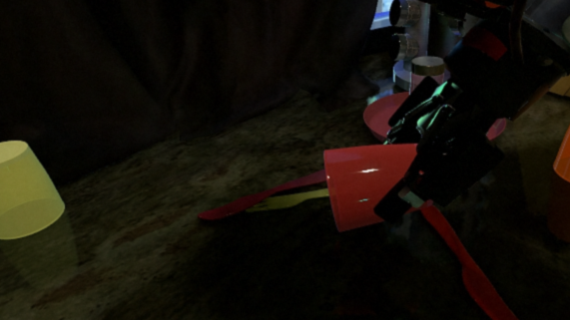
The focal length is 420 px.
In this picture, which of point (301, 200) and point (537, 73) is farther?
point (301, 200)

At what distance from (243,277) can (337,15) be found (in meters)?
0.54

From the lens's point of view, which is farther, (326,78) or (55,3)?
(326,78)

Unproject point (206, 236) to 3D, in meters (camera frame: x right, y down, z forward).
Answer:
(-0.079, 0.077, 0.423)

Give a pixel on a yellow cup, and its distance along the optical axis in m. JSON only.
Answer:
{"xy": [1, 171], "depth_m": 0.419}

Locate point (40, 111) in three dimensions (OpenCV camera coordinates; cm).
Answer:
(-31.8, -6.4, 55.5)

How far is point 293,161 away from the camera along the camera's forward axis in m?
0.54

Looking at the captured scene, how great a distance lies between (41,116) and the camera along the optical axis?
556 mm

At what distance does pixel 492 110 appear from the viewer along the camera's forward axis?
29.9 centimetres

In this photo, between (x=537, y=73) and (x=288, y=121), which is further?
(x=288, y=121)

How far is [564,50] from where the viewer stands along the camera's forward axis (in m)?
0.28

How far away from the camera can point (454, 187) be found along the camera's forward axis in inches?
11.65

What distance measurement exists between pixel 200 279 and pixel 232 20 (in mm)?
408

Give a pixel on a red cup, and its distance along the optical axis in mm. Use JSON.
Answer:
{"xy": [387, 164], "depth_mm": 344}

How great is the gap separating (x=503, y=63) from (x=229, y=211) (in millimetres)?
286

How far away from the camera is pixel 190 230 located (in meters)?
0.43

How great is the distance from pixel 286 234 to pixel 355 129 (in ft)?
0.81

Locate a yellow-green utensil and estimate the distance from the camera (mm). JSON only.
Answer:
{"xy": [280, 201], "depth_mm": 455}

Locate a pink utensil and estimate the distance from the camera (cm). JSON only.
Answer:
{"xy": [226, 209], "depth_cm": 44.4}

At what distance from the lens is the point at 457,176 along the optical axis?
0.29m

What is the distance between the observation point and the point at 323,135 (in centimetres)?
59.7
